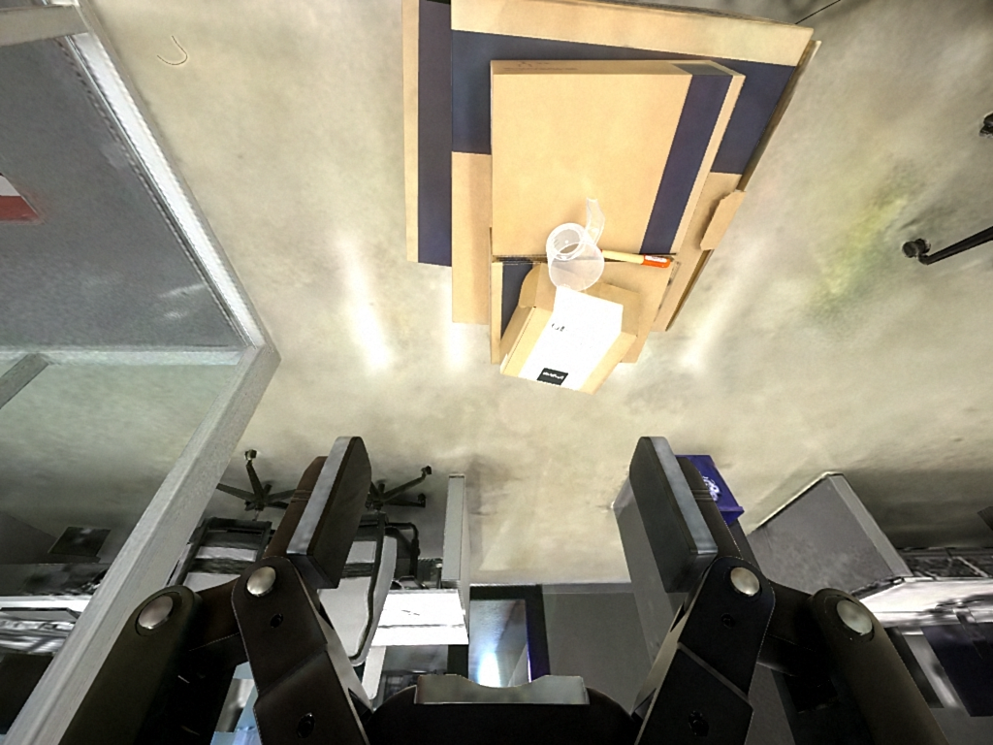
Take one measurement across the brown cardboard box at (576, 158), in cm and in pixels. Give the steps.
Real size ≈ 31.6 cm
Edges: (491, 158), (714, 158)
Apparent size = 714 − 491 = 223 px
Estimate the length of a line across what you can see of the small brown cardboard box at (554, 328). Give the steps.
Real size ≈ 21.6 cm
Edges: (512, 315), (627, 351)
Apparent size = √((627 − 512)² + (351 − 315)²) = 121 px
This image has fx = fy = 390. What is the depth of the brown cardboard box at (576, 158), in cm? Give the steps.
Depth = focal length × real size / apparent size = 390 × 31.6 / 223 = 55.3 cm
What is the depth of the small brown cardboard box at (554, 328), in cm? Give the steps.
Depth = focal length × real size / apparent size = 390 × 21.6 / 121 = 69.6 cm
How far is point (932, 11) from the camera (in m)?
0.963
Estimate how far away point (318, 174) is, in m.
1.215
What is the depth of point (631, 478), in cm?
12.5
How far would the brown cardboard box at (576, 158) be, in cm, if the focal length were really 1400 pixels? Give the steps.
Depth = focal length × real size / apparent size = 1400 × 31.6 / 223 = 198.4 cm
